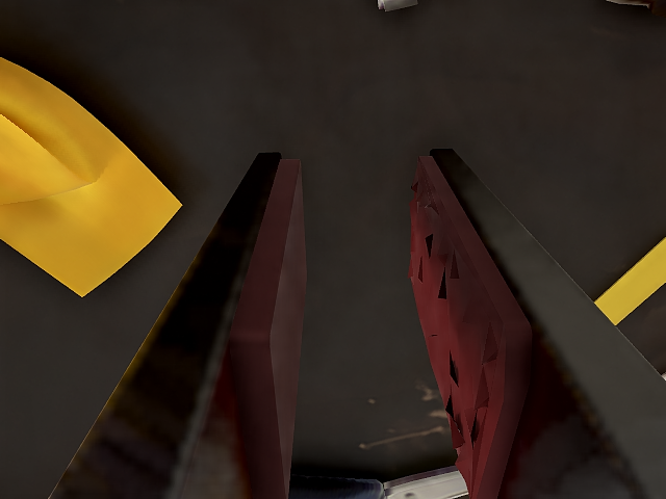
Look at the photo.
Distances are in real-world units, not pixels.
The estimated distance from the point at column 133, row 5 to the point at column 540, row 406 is 0.103 m.
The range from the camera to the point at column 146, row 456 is 0.026 m.
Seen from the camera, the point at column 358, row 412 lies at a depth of 0.154 m.
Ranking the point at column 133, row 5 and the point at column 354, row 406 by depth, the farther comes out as the point at column 354, row 406.
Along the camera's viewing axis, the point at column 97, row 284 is 0.119 m out.
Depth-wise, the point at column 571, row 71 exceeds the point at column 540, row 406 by 0.070 m.
